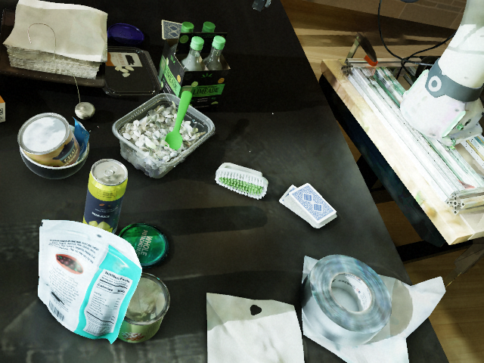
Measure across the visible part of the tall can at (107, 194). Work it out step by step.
Real size ≈ 5.6 cm
Opposite edges: (87, 191), (123, 198)
Size in pixels = sqrt((123 - 87)^2 + (198 - 191)^2) = 37 px
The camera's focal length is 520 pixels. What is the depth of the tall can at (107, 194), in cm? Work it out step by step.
Depth = focal length * real size / size in pixels = 520 * 5.6 / 37 = 78.7 cm
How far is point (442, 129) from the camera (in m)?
1.203
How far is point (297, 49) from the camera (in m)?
1.500
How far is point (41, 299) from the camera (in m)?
0.785
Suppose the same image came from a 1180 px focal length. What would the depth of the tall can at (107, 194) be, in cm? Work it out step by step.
Depth = focal length * real size / size in pixels = 1180 * 5.6 / 37 = 178.6 cm
